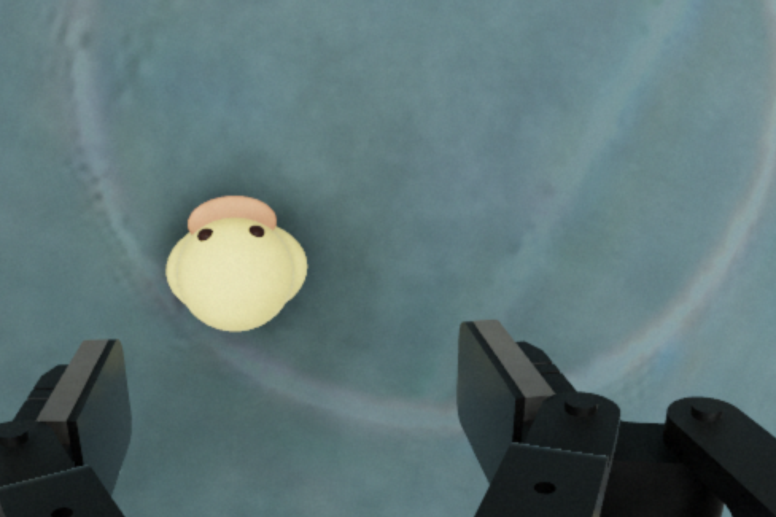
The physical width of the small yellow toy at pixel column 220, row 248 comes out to 3.3 cm.
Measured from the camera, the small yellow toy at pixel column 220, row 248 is 19.0 cm away.
